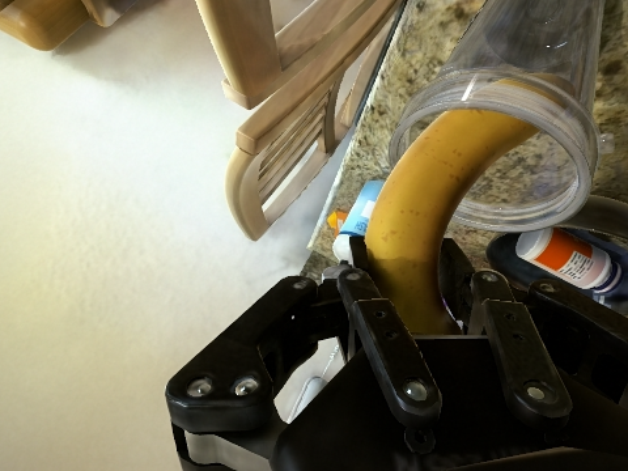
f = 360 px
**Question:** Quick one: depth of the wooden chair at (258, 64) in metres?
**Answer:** 0.365 m.

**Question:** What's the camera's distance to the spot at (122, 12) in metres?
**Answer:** 1.101 m.

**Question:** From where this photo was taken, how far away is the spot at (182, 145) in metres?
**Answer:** 1.014 m.

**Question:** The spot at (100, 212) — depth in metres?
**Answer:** 0.932 m.

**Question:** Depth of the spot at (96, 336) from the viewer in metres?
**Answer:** 0.845 m.

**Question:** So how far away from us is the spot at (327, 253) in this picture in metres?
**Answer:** 0.914 m.

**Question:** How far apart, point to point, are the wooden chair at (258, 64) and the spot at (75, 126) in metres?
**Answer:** 0.846 m.

